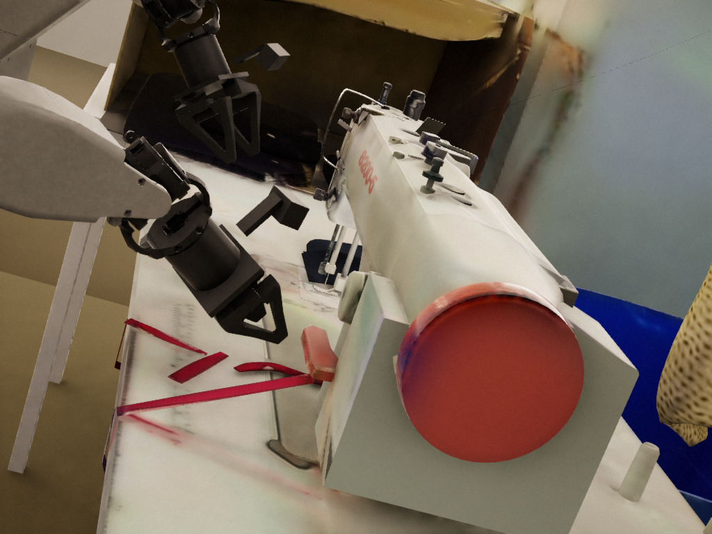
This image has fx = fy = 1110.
<question>How far back from the lens is the red ribbon at (279, 368)?
(1) 56 centimeters (2) 115 centimeters</question>
<answer>(2)</answer>
<question>Please tell me the depth of pixel (412, 313) as seen from the camera.
(1) 41 centimeters (2) 85 centimeters</question>
<answer>(2)</answer>
<question>depth check: the red sewing machine lever at (324, 366) vs the red sewing machine handwheel at (484, 347), which is farther
(1) the red sewing machine lever (2) the red sewing machine handwheel</question>
<answer>(1)</answer>
<question>Check whether pixel (152, 279) lies at a greater depth than pixel (297, 208).
(1) No (2) Yes</question>
<answer>(2)</answer>
<question>As seen in the photo, which lies farther from the camera: pixel (564, 263) or pixel (397, 107)?
(1) pixel (397, 107) (2) pixel (564, 263)</question>
<answer>(1)</answer>
<question>What is the depth value of pixel (667, 268)?
(1) 448 centimeters (2) 216 centimeters (3) 104 centimeters (4) 50 centimeters</question>
<answer>(2)</answer>
<question>Would you say pixel (521, 198) lies more than 400 centimeters from where the camera is?
(1) No (2) Yes</question>
<answer>(1)</answer>
